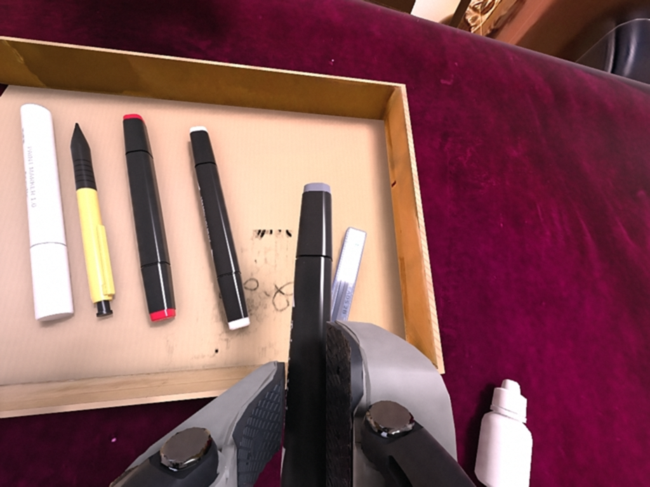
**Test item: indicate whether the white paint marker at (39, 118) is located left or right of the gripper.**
left

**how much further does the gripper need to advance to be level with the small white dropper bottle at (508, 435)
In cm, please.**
5.3 cm

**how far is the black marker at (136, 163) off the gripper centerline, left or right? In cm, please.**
left 12.0 cm

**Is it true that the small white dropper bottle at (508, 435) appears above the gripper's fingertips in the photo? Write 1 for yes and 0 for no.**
0

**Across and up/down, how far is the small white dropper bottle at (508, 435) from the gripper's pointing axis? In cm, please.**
right 11.6 cm, then down 7.1 cm

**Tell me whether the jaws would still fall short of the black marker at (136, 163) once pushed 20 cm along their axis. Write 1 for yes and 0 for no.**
0

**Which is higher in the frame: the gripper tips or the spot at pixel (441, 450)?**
the gripper tips

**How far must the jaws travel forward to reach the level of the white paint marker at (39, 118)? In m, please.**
0.092 m

